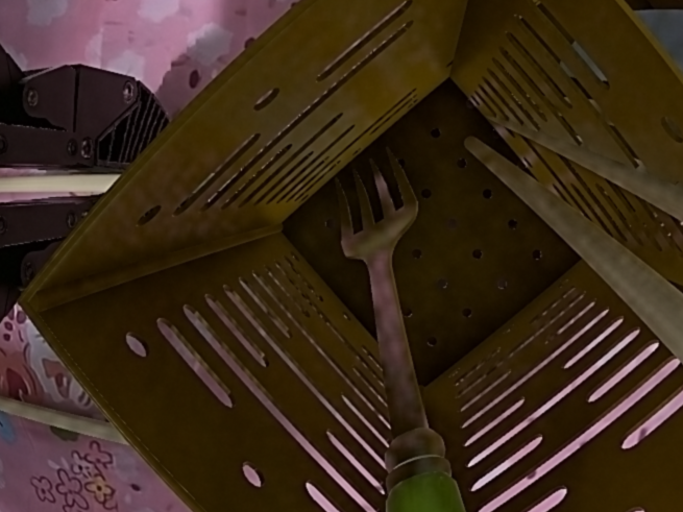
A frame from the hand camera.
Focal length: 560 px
**Question:** At what distance from the camera does point (75,186) appear? Report lengths in centimetres.
**Answer:** Around 19.2 cm.

**Question:** What's the distance from my viewpoint to point (317,203)? Report lengths in centimetres.
**Answer:** Around 18.2 cm.

**Question:** Give the depth of point (265,448) relative to the camera. Report lengths in centimetres.
**Answer:** Around 8.4 cm.

**Question:** i need the depth for point (555,21)
Report lengths in centimetres.
**Answer:** Around 16.4 cm.

**Question:** Tell me the distance between the camera and point (47,388). Report lengths in centimetres.
**Answer:** Around 21.4 cm.

**Question:** Please determine how far apart point (265,448) and point (196,385) are. Report lengths in centimetres.
**Answer:** Around 1.5 cm.

**Question:** Distance of point (333,75) from the lens? Report lengths in centimetres.
**Answer:** Around 8.1 cm.

**Question:** Give me the range from the camera to point (196,385). Report lengths in centimetres.
**Answer:** Around 8.1 cm.

